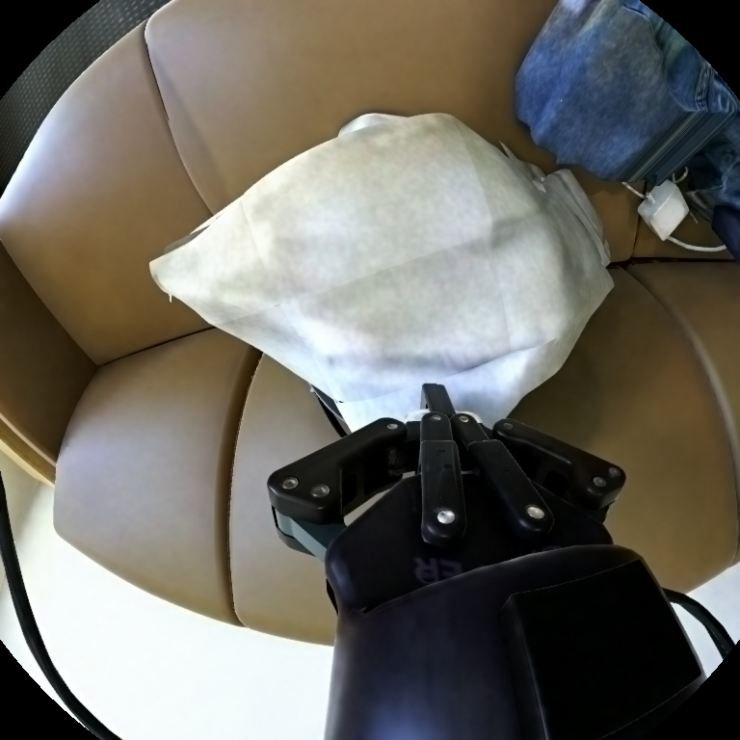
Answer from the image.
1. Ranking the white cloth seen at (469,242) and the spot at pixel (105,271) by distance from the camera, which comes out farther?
spot at pixel (105,271)
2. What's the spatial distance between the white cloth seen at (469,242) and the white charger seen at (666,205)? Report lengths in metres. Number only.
0.374
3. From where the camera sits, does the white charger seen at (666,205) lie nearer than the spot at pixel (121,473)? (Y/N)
Y
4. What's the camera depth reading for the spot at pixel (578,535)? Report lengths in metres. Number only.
0.066
